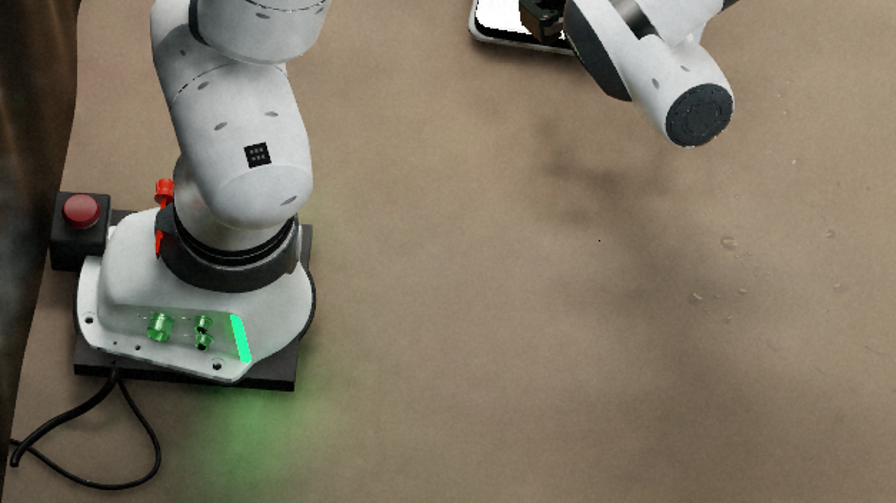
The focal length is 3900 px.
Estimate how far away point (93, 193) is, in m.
3.778
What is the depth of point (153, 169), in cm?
386.1
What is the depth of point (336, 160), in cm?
387.6
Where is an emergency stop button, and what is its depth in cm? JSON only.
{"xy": [83, 217], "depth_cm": 374.0}
